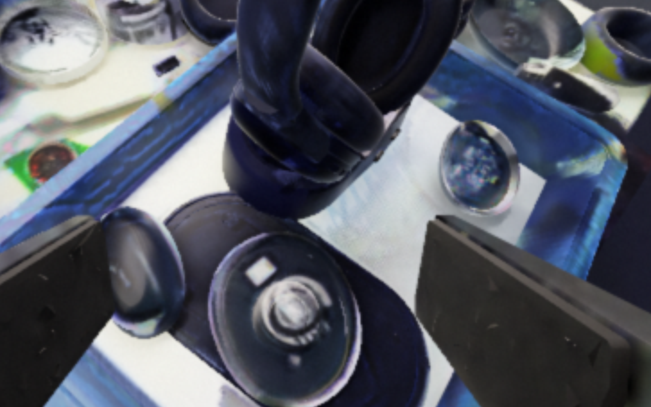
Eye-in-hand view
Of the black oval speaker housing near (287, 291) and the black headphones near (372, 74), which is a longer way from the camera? the black headphones
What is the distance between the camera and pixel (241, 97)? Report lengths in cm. ~15.2 centimeters
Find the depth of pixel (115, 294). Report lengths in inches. ~6.2 inches
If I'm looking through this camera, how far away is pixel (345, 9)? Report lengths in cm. ~21.5 centimeters
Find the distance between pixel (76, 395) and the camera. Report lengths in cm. ~12.8 centimeters
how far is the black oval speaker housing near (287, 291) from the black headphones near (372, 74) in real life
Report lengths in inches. ~5.9 inches
